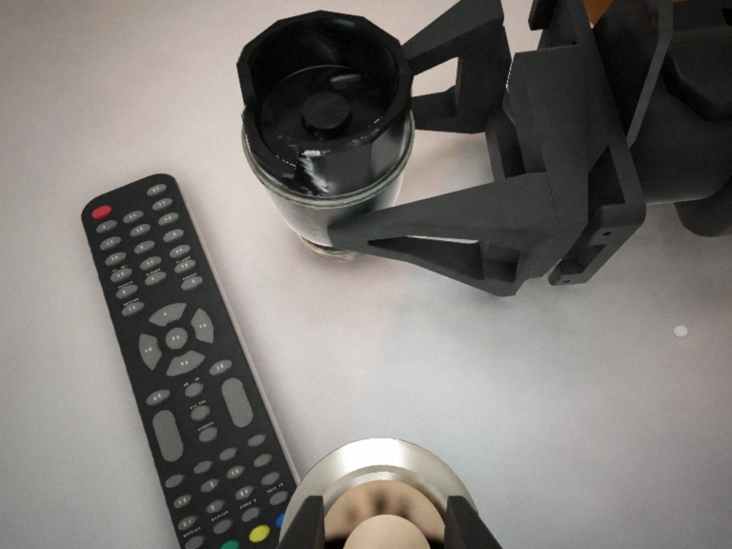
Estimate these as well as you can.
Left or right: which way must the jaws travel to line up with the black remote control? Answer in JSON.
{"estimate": "left"}
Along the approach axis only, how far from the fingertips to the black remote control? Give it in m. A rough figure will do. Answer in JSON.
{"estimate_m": 0.10}
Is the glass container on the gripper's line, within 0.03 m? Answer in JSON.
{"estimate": false}
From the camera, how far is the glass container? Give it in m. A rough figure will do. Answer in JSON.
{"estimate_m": 0.15}
